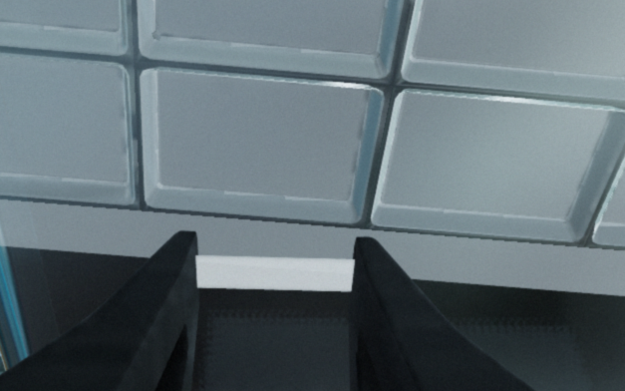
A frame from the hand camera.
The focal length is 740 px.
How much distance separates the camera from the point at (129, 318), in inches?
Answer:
3.2 inches
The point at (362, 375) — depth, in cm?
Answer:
10.5 centimetres
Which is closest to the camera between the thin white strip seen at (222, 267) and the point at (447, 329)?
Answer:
the point at (447, 329)
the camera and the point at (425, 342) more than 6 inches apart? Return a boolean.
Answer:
false
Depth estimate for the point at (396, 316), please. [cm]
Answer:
8.4 centimetres
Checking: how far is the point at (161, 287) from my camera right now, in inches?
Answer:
3.5 inches
